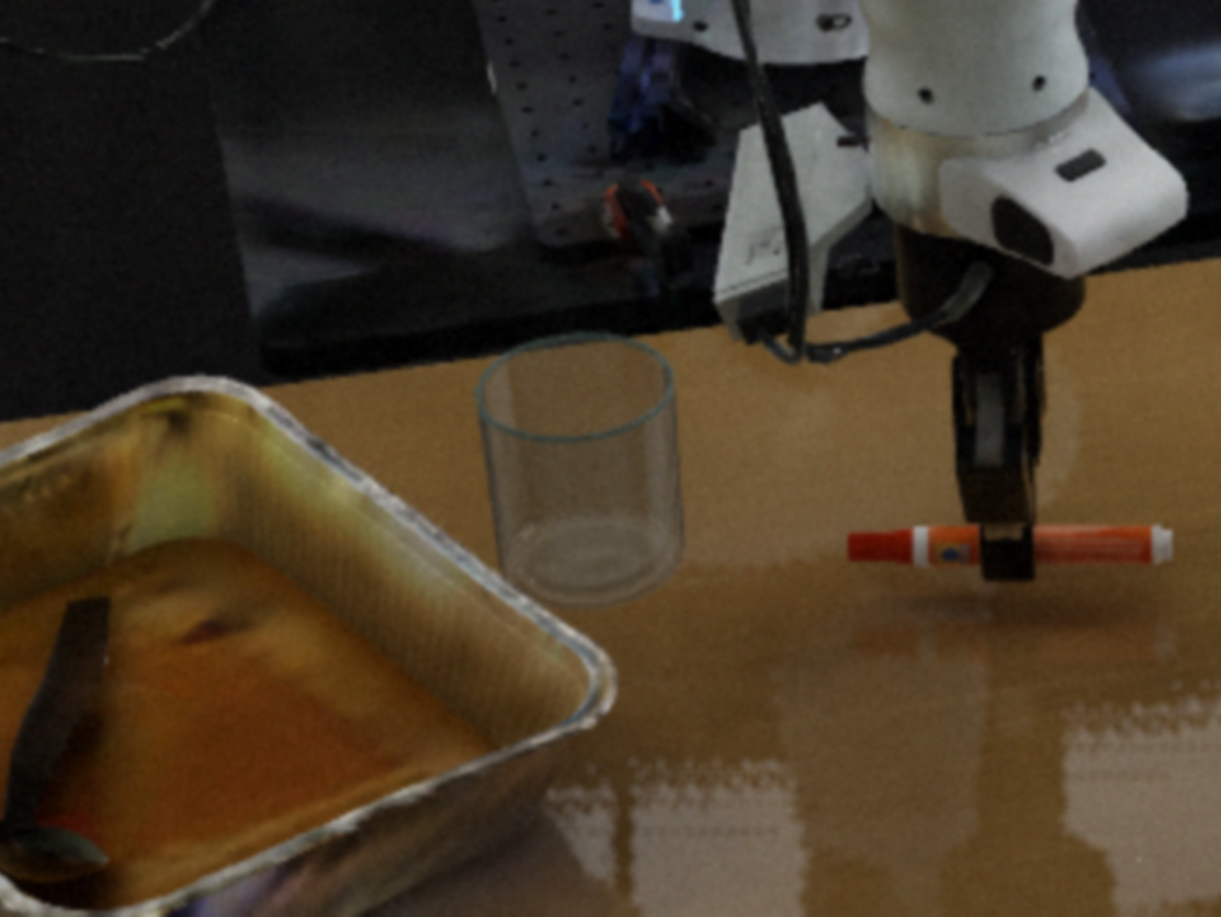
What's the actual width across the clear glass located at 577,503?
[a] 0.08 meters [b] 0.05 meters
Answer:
[a]
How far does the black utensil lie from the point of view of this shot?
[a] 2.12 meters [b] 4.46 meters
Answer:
[a]
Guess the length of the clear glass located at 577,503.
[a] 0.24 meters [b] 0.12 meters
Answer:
[b]
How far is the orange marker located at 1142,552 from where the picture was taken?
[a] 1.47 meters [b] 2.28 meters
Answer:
[b]
